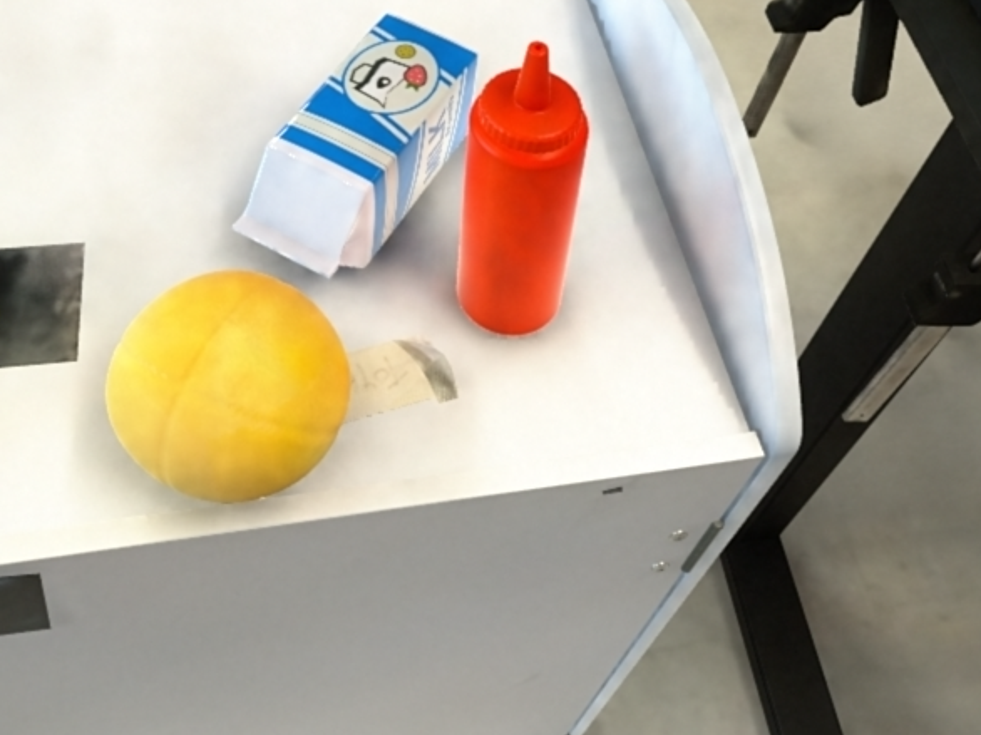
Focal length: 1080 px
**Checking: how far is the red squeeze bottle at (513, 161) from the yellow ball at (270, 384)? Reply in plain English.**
Estimated: 9 centimetres.

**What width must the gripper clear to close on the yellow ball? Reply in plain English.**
Just about 6 centimetres.

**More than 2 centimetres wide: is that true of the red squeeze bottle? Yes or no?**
Yes.

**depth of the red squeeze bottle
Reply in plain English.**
Its depth is about 30 centimetres.

